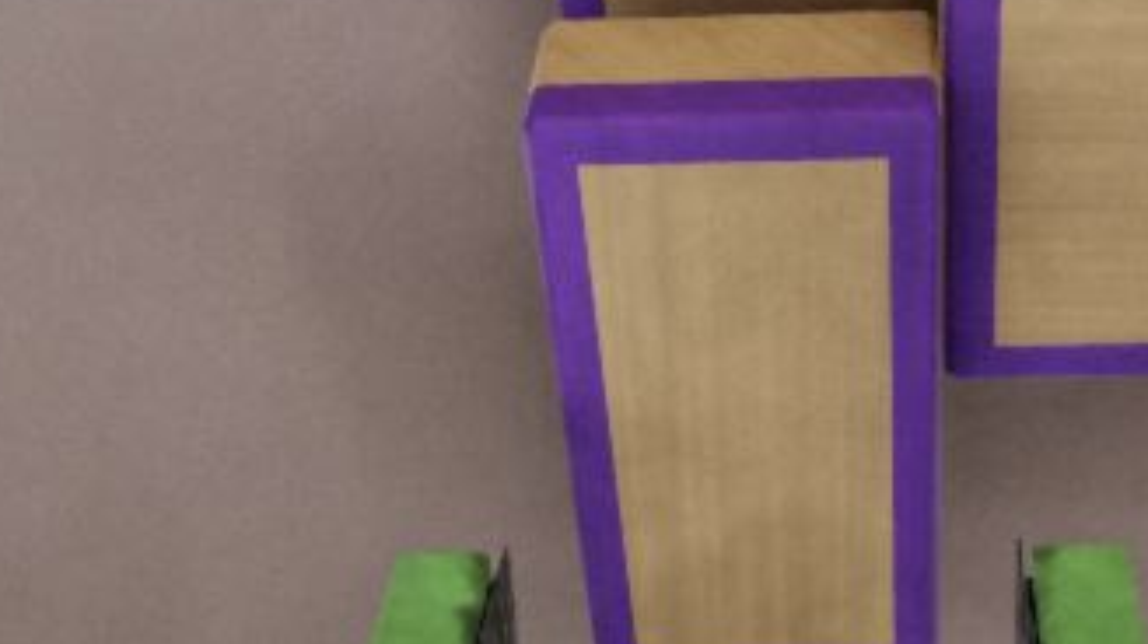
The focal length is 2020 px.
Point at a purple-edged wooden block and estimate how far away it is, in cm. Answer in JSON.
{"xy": [810, 344], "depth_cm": 16.2}
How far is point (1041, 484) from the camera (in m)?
0.216
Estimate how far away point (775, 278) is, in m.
0.158
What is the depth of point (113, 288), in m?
0.208
